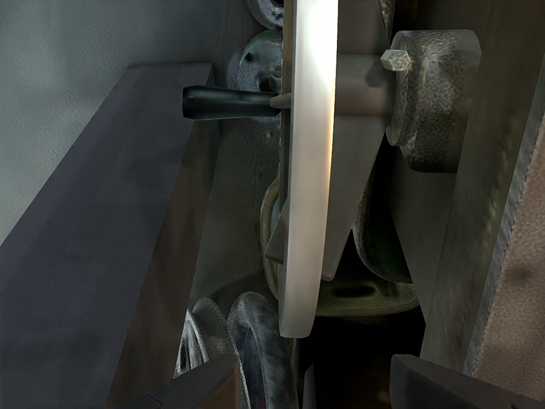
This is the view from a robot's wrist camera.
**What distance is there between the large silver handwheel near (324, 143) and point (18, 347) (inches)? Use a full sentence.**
From the large silver handwheel near (324, 143) to point (18, 347) it is 12.1 in.

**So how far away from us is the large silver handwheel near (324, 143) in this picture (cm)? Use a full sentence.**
The large silver handwheel near (324, 143) sits 20.5 cm from the camera.

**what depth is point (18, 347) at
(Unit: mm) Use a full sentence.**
The camera sees point (18, 347) at a depth of 412 mm.

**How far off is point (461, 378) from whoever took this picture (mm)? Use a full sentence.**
The distance between the lens and point (461, 378) is 103 mm.

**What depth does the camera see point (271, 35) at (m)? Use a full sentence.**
In camera coordinates, point (271, 35) has a depth of 0.911 m.

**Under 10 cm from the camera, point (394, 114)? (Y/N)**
N

